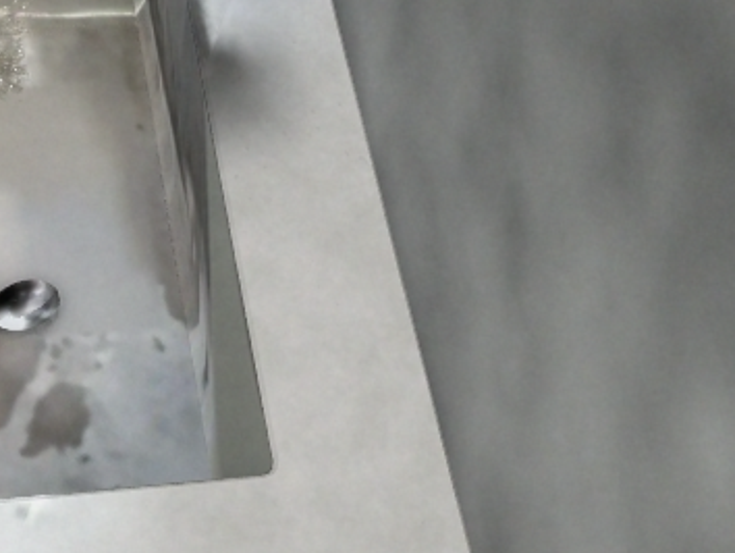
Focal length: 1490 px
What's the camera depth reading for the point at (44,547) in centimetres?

88.7 cm

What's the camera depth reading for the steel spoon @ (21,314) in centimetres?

113.7 cm

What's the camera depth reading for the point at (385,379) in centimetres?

100.3 cm

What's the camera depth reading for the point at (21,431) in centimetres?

109.1 cm

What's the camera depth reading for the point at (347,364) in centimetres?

100.2 cm

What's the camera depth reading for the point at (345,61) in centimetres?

114.0 cm

